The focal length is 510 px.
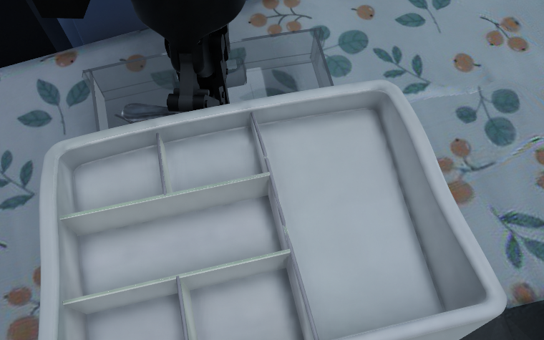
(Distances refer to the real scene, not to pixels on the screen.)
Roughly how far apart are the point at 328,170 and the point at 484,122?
0.308 meters

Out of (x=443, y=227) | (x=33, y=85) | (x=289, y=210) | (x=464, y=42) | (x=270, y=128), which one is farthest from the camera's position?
(x=464, y=42)

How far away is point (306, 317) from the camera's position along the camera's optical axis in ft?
0.817

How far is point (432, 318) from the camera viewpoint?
9.14 inches

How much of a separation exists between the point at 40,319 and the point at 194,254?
0.293 feet

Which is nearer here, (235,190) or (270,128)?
(235,190)

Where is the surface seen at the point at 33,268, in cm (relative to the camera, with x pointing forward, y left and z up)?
(48.1, 22.6, -9.3)

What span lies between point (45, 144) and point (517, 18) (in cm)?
55.6

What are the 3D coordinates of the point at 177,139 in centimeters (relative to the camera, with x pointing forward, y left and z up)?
(32.6, 6.1, 1.9)

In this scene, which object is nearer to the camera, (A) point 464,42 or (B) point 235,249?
(B) point 235,249

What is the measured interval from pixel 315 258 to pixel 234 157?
8.2 centimetres

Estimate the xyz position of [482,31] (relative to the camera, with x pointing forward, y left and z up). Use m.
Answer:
(0.599, -0.248, 0.164)

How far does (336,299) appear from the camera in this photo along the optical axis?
0.946 feet

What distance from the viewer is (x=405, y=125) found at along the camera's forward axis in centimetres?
29.4

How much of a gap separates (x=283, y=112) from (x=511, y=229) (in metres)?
0.310

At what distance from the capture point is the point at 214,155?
32.3 cm

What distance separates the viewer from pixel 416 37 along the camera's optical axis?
593 millimetres

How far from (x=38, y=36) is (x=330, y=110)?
21.98 inches

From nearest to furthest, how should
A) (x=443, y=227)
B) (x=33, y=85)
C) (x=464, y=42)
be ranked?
(x=443, y=227), (x=33, y=85), (x=464, y=42)

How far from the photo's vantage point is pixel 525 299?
1.577 feet

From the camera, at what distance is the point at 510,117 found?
21.90 inches

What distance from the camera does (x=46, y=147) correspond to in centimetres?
52.8
